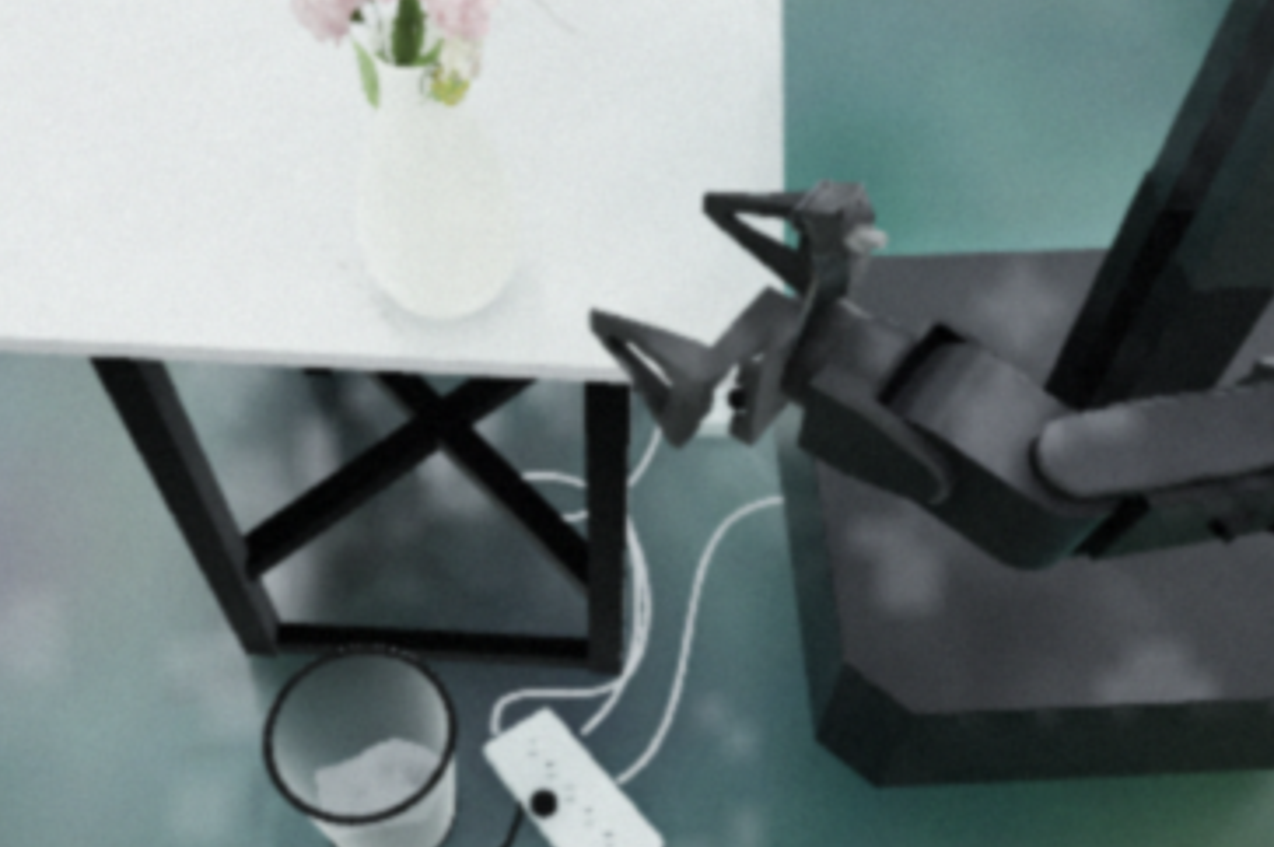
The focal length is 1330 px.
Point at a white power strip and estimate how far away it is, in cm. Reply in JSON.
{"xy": [607, 841], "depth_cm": 149.0}
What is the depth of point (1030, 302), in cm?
158.8
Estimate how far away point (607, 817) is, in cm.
150.4
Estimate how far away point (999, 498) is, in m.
0.626
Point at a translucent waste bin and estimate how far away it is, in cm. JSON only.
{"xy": [397, 726], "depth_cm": 151.6}
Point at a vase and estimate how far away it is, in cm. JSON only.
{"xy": [453, 197], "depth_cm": 85.1}
